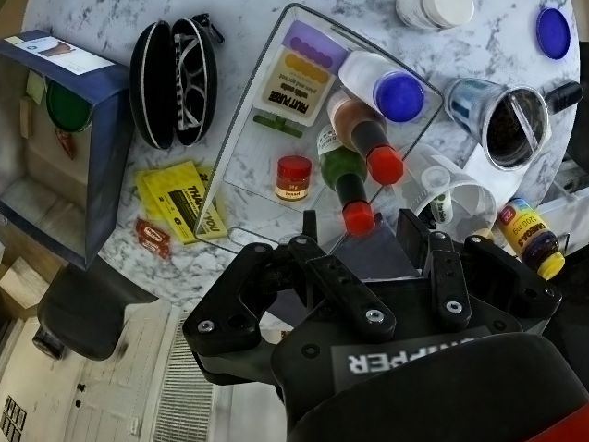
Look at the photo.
[request] Compute the lateral displacement of the spot at pixel 498,27 from the center of the fingertips.
[reply] 23.3cm right
[request] Along the gripper's pointing direction, would the supplement bottle at pixel 530,234 lie beyond a 35cm advance? Return a boolean.
[reply] false
[request] Which of the spot at pixel 391,17 and the spot at pixel 126,12 sits nearer to my fingertips?
[reply] the spot at pixel 391,17
